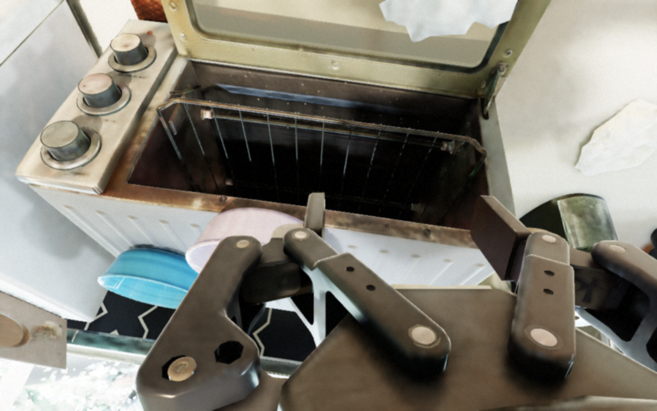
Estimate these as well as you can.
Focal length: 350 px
Prompt: what depth is the oven rack at (255, 109) at
a: 0.33 m
b: 0.21 m
c: 0.51 m
Response: a

Prompt: which one closer to camera, the point at (140, 277) or the whitish scrap at (626, 146)?
a: the whitish scrap at (626, 146)
b: the point at (140, 277)
Response: b

Prompt: Camera-to-point at (206, 130) range?
a: 0.99 m
b: 0.46 m
c: 2.15 m
d: 4.65 m
Response: b

Prompt: Give me the range from the camera to the point at (260, 397).
a: 0.07 m
b: 0.03 m
c: 0.05 m
d: 0.02 m
Response: a

Prompt: The point at (12, 65) — depth?
a: 0.51 m
b: 0.34 m
c: 0.23 m
Response: b

Prompt: Range to the point at (175, 167)?
a: 0.22 m
b: 0.39 m
Response: b

Prompt: Looking at this photo, is the point at (487, 243) farther from the camera than the point at (489, 96)?
a: No
b: Yes
Response: a

Prompt: How much distance lies between the oven rack at (255, 109) and the whitish scrap at (626, 146), point to point?
a: 0.50 m
b: 0.76 m
c: 1.14 m
Response: a

